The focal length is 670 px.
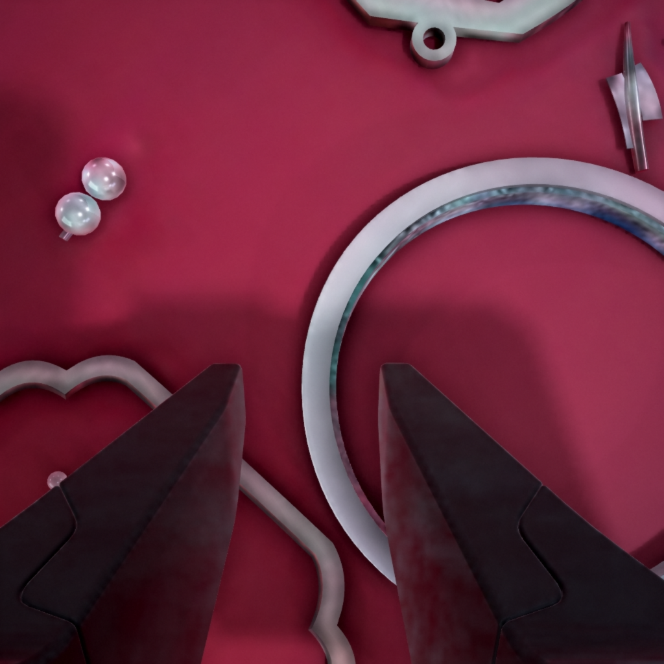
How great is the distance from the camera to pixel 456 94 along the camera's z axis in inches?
5.52

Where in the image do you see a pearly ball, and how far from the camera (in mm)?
[84,214], 128 mm

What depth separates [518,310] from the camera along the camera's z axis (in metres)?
0.132

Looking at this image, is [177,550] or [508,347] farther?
[508,347]

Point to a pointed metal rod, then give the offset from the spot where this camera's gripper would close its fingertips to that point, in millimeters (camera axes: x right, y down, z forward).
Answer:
[631, 84], offset (64, -60, 39)

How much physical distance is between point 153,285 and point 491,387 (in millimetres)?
69

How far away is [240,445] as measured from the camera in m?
0.092

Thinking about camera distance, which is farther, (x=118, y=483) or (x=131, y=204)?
(x=131, y=204)

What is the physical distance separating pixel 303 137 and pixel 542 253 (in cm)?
5.4

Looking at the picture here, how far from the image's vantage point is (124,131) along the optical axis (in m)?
0.139

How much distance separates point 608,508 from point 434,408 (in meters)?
0.066

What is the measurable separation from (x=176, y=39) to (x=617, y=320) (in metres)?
0.108

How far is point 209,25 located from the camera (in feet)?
0.471

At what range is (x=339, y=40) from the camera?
0.468 feet

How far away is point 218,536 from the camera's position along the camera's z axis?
8.1cm

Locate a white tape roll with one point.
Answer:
(407, 219)

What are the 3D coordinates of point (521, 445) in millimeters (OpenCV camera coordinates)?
(36, 22, 127)

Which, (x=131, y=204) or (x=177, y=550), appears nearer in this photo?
(x=177, y=550)

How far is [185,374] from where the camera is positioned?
0.130 meters

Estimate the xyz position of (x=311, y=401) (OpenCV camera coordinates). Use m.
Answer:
(-0.004, 0.013, 0.123)
